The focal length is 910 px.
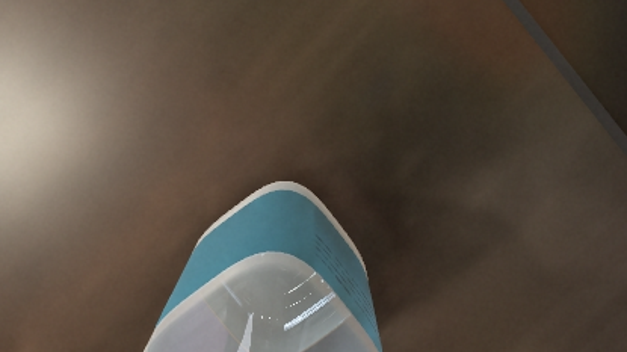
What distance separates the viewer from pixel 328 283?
23.3cm

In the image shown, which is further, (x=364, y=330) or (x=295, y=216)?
(x=295, y=216)

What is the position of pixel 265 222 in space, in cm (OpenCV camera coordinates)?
(-1.4, 1.4, 26.2)

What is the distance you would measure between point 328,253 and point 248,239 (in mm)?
26

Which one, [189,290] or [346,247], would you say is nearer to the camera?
[189,290]

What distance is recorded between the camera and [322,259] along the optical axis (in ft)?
0.815

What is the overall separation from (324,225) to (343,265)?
0.022 m

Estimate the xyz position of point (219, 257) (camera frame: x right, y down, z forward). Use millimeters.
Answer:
(-26, 23, 251)

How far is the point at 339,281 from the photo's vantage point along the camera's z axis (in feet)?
0.810

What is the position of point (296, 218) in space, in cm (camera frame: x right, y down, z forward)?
(-0.5, 1.3, 27.0)

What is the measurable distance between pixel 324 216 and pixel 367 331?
7.2 cm

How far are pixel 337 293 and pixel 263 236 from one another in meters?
0.027

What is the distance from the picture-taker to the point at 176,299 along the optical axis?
242mm

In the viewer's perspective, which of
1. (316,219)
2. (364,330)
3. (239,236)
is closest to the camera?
(364,330)

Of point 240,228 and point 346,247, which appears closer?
point 240,228

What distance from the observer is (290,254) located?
0.231 metres

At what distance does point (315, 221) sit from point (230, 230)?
0.086 ft

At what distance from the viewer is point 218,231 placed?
11.63 inches

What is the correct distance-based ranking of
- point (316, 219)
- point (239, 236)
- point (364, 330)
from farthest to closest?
point (316, 219) > point (239, 236) > point (364, 330)

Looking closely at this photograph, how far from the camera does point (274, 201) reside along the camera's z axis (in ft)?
0.946

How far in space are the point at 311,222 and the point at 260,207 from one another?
19 millimetres

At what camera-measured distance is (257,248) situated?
0.773 ft

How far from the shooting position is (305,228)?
0.866ft
